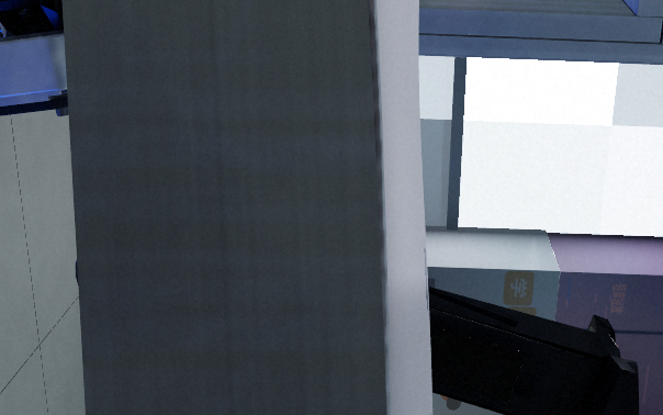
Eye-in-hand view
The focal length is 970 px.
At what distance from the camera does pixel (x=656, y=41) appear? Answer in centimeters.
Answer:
Maybe 69.6 cm.
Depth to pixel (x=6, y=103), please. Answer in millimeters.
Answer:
Approximately 376 mm.
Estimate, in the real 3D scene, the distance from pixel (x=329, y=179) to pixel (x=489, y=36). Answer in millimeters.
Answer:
My estimate is 675 mm.
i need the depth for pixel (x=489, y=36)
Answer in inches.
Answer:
Close to 28.0 in.
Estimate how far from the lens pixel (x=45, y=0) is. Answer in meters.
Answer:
Looks like 0.432 m.
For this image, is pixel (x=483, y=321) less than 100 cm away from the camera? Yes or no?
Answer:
Yes
